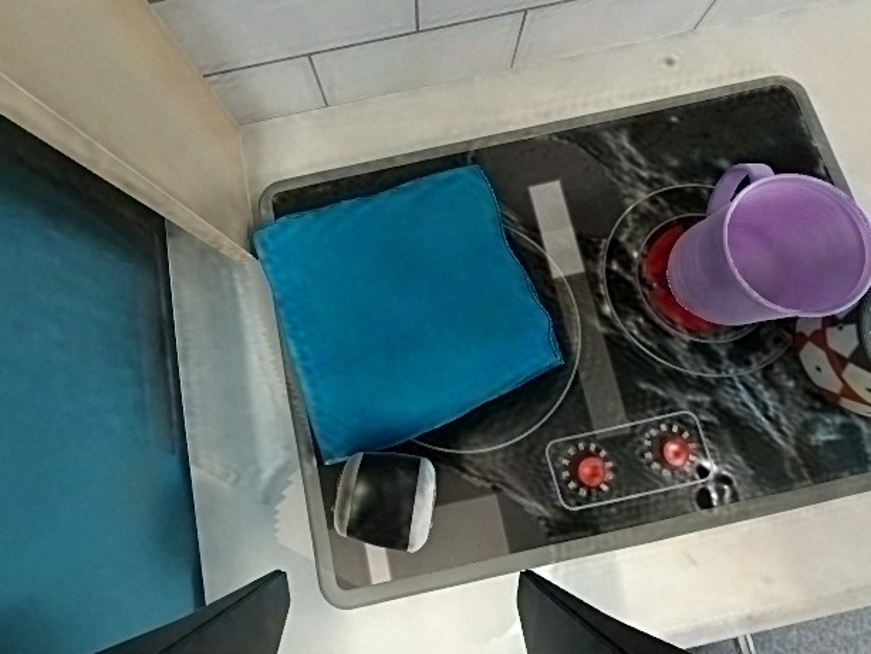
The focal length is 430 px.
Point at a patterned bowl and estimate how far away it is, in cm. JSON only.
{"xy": [844, 373], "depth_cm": 16.9}
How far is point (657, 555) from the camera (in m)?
0.180
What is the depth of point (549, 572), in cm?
18.0
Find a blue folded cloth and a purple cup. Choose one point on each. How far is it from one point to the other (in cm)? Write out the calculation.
Blue folded cloth: at (382, 337), depth ≈ 18.7 cm
Purple cup: at (813, 267), depth ≈ 16.5 cm
Offset in the image plane ≈ 17.0 cm
Depth offset = 18.7 − 16.5 = 2.2 cm
Distance = √(offset in the image plane² + depth offset²) = √(17.0² + 2.2²) = 17.1 cm
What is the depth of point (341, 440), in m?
0.182
